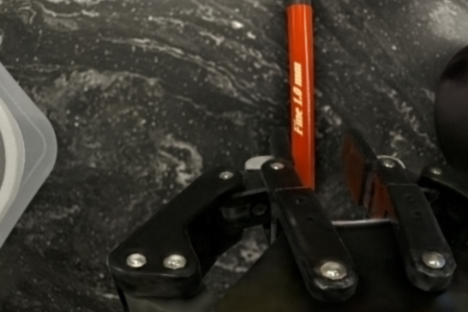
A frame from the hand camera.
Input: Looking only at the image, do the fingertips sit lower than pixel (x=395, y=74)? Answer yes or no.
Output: Yes.
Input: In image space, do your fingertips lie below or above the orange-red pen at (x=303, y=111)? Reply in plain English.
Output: In the image, the fingertips are below the orange-red pen at (x=303, y=111).
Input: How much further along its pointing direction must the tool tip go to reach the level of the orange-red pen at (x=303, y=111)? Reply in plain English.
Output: The gripper's remaining advance to be level with the orange-red pen at (x=303, y=111) is 1.9 centimeters.
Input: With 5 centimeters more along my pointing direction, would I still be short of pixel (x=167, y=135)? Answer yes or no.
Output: no
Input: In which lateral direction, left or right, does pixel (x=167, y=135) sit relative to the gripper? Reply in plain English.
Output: Relative to the gripper, pixel (x=167, y=135) is on the left.
